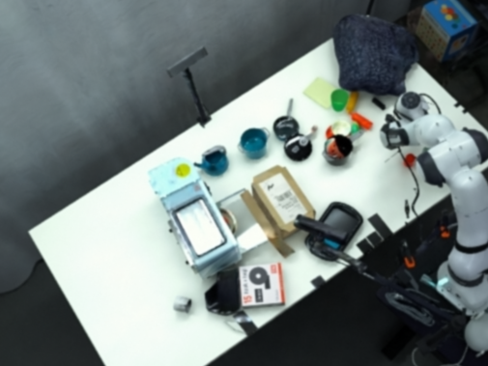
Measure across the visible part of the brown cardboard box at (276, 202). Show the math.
Actual span ≈ 27.8 cm
Edges: (257, 174), (296, 232)
Span in pixels = √((296 - 257)² + (232 - 174)²) = 70 px
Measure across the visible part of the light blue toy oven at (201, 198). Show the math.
Actual span ≈ 47.6 cm
Edges: (180, 157), (235, 264)
Span in pixels = √((235 - 180)² + (264 - 157)²) = 120 px
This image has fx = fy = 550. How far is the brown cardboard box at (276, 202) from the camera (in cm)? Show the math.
Depth = focal length × actual span / span in pixels = 550 × 27.8 / 70 = 218.4 cm
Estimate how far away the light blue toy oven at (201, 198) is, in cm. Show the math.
Depth = focal length × actual span / span in pixels = 550 × 47.6 / 120 = 218.2 cm
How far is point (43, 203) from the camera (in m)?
2.710
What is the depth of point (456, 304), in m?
2.052
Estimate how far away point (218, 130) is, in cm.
246.3
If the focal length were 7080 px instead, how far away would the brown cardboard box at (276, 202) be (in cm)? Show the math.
Depth = focal length × actual span / span in pixels = 7080 × 27.8 / 70 = 2811.8 cm
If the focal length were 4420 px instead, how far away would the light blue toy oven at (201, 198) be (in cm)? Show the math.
Depth = focal length × actual span / span in pixels = 4420 × 47.6 / 120 = 1753.3 cm
